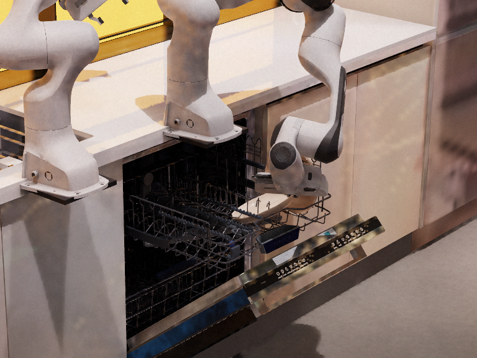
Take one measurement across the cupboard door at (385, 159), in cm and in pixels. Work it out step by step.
Physical span ≈ 67.9 cm
Edges: (379, 249), (392, 57)
Span in pixels = √((392 − 379)² + (249 − 57)²) = 192 px
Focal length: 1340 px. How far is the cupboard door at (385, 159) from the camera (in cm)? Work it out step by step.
Depth = focal length × physical span ÷ span in pixels = 1340 × 67.9 ÷ 192 = 473.9 cm
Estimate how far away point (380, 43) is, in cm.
433.1
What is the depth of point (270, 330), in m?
4.278
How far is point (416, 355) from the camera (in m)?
4.168
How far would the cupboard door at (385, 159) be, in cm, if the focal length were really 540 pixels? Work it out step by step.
Depth = focal length × physical span ÷ span in pixels = 540 × 67.9 ÷ 192 = 191.0 cm
